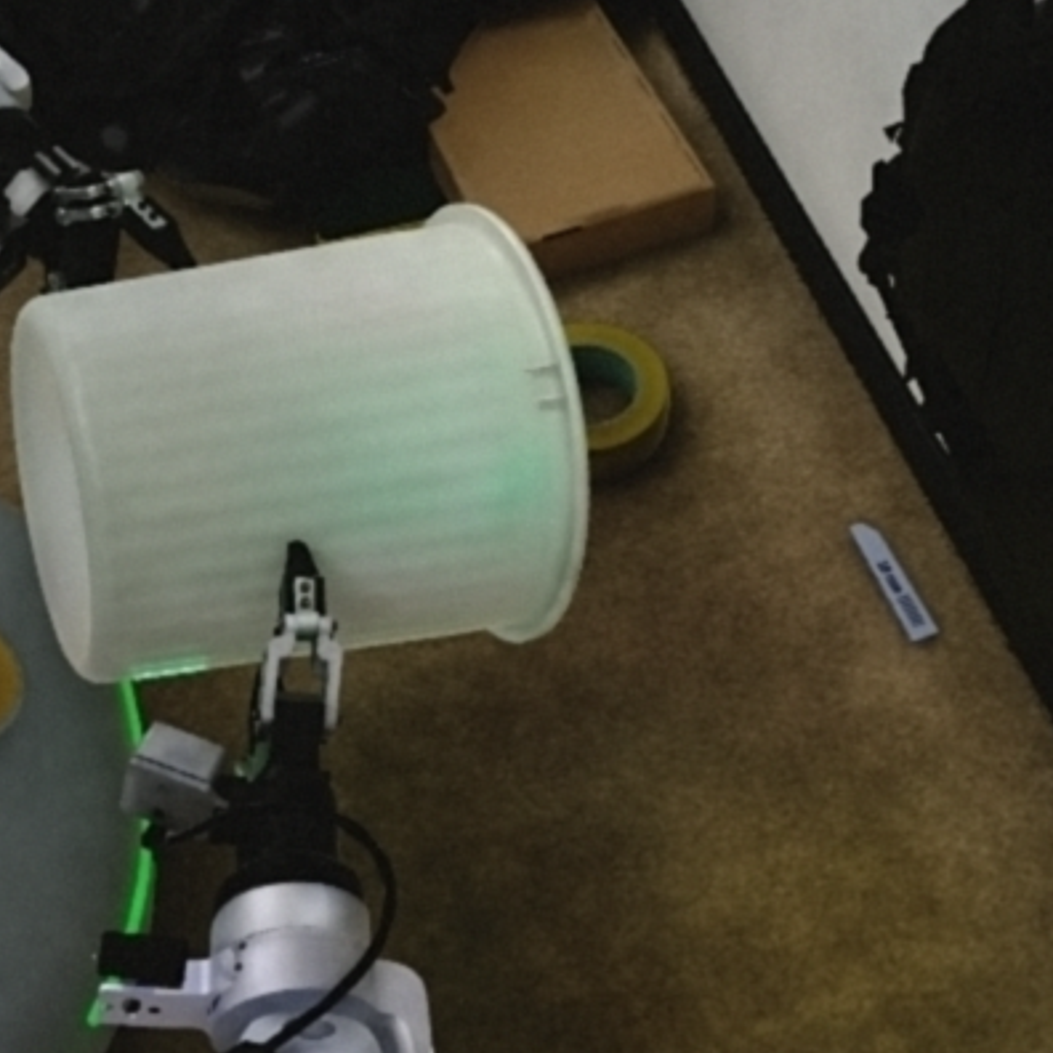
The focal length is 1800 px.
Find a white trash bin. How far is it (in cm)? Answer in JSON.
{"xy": [272, 413], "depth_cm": 91.8}
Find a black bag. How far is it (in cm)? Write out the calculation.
Position in the image: (179, 134)
Edges: (190, 193), (247, 24)
Apparent size = √((247 - 190)² + (193 - 24)²) = 178 px
True size ≈ 15.6 cm
Distance from the camera = focal length · true size / apparent size = 1800 · 15.6 / 178 = 157.8 cm
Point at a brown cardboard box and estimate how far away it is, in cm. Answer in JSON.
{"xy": [546, 107], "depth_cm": 153.9}
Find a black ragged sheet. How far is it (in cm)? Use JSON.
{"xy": [1022, 291], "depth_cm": 91.6}
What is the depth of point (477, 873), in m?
1.168
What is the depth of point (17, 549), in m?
1.120
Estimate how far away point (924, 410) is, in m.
1.078
